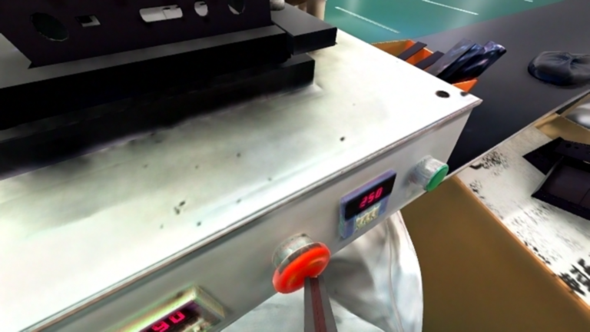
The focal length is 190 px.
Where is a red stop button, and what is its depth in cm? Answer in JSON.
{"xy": [283, 275], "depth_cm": 10.7}
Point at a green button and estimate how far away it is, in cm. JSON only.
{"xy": [444, 170], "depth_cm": 16.0}
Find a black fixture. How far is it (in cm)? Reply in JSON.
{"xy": [241, 64], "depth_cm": 10.1}
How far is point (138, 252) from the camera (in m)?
0.08
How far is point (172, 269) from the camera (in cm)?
8.8
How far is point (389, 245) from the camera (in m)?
0.27
